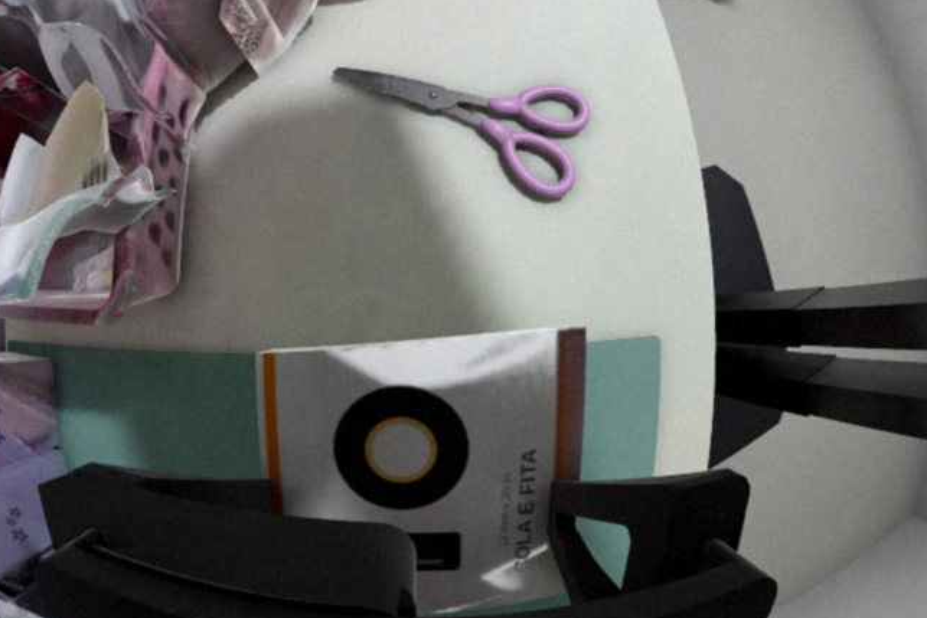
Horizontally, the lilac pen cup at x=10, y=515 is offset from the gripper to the left.
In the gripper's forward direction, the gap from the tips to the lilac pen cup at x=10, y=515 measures 1.0 centimetres.
